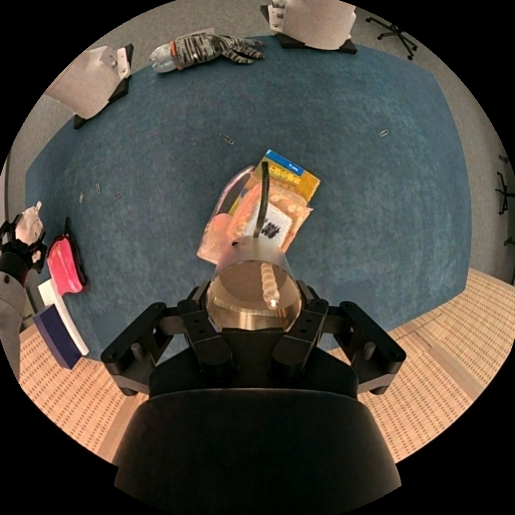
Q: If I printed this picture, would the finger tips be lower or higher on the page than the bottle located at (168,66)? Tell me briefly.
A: In the picture, the finger tips appear lower than the bottle located at (168,66).
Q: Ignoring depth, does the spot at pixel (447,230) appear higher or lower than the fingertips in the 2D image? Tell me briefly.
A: The spot at pixel (447,230) is higher in the 2D image.
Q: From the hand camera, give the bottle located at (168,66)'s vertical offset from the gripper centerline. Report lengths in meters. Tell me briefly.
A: 0.357 meters up relative to the gripper axis.
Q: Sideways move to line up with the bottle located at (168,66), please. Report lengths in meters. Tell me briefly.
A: Estimate: 0.156 meters to the left.
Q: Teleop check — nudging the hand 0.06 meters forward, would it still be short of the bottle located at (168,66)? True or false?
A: true
